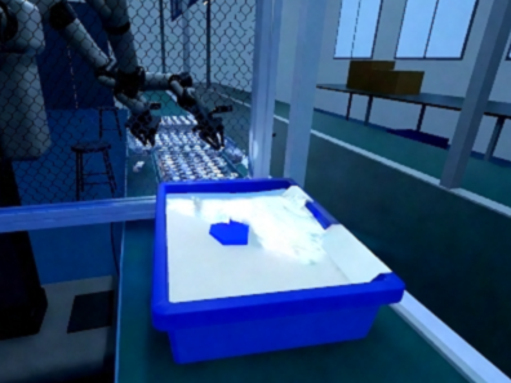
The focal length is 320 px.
the blue crate at pixel (314, 285) width, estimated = 30.9 cm
lens-to-blue crate at pixel (314, 285) distance = 43.8 cm
